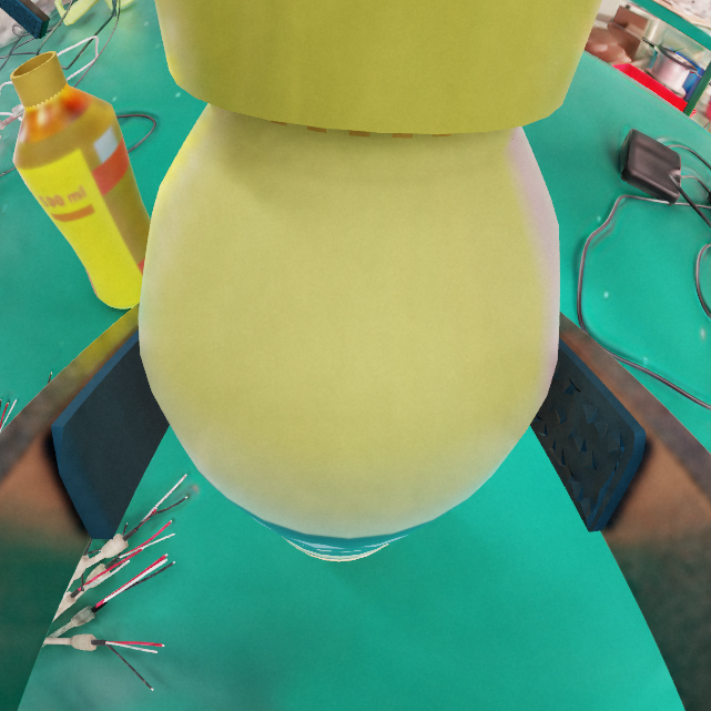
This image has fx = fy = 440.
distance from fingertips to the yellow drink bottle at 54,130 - 8 in.
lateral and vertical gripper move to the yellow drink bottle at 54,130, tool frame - Left by 6 in; up by 3 in.
